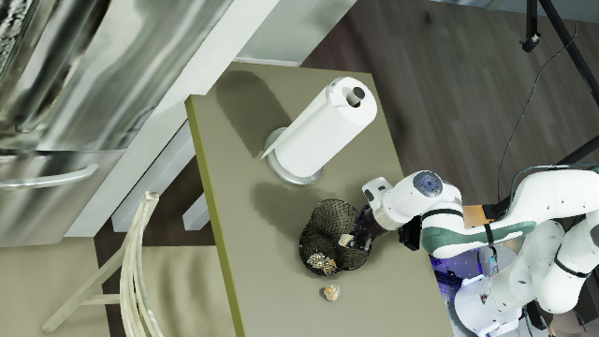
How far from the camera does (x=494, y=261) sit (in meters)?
2.80

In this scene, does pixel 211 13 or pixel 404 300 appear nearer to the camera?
pixel 211 13

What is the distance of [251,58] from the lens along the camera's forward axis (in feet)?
12.72

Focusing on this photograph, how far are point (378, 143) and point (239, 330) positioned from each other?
0.78m

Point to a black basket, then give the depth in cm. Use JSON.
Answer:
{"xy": [313, 214], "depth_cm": 245.1}

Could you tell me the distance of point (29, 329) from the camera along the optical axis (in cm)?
298.4

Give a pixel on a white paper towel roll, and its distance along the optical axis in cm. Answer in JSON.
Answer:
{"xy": [312, 145], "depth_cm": 244.5}

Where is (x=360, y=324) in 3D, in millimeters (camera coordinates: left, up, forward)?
(-157, -399, 2453)

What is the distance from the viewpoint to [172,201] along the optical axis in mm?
3470

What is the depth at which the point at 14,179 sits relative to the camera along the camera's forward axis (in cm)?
250.3

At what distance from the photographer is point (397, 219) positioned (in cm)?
223.9

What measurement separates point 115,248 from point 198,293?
73.6cm

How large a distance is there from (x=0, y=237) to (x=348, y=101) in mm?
1233

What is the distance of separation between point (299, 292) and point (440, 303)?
17.55 inches

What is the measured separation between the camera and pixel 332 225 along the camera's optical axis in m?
2.53

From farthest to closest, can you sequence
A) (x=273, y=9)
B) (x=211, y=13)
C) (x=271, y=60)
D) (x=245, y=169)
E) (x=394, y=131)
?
(x=394, y=131)
(x=271, y=60)
(x=273, y=9)
(x=245, y=169)
(x=211, y=13)

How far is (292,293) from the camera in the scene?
7.853 ft

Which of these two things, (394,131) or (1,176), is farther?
(394,131)

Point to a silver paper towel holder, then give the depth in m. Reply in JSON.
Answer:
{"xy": [279, 168], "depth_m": 2.544}

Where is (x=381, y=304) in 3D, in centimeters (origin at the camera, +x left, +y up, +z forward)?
(-21.5, -35.8, 251.6)
